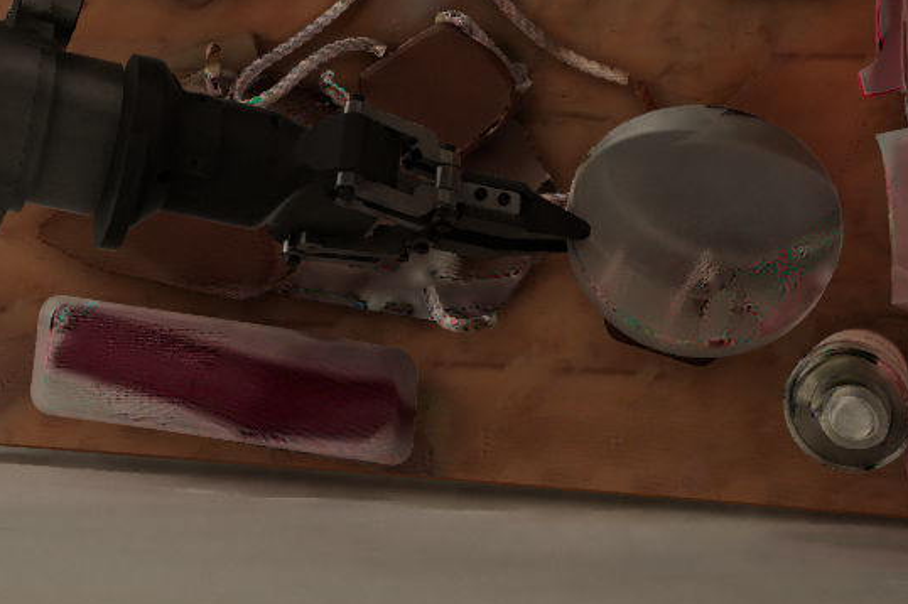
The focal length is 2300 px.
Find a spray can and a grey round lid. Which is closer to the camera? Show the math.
Spray can: at (827, 404), depth ≈ 87.3 cm
Grey round lid: at (696, 183), depth ≈ 96.1 cm
Comparison: 87.3 < 96.1
Closer to the camera: spray can
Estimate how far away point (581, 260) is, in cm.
94.8
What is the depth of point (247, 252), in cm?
109.1
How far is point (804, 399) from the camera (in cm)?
88.5
